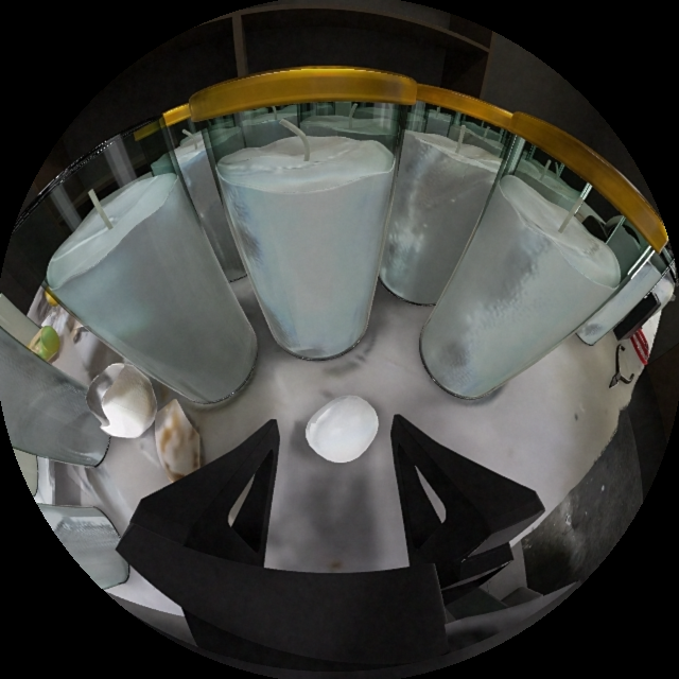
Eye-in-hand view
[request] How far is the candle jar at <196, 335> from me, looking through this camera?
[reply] 87 mm
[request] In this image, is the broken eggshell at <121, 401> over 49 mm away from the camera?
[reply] yes
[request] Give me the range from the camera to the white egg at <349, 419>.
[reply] 104 mm
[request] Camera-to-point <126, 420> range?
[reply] 90 mm
